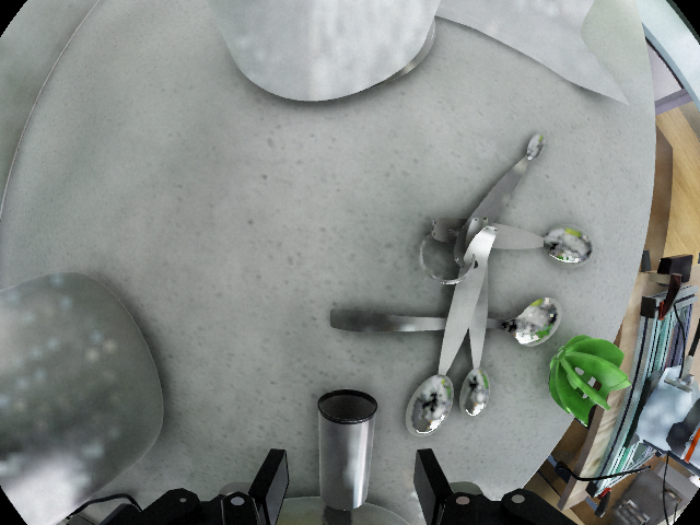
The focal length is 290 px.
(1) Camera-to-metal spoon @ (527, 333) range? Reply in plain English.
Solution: About 147 mm from the camera.
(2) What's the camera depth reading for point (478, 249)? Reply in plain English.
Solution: I'd estimate 144 mm.
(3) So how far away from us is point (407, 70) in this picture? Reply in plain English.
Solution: The camera is 145 mm from point (407, 70).
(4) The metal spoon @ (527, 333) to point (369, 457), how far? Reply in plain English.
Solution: 120 mm
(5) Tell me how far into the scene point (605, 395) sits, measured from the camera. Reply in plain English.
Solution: Estimated at 121 mm.
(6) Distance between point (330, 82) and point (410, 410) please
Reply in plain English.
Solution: Somewhere around 191 mm.
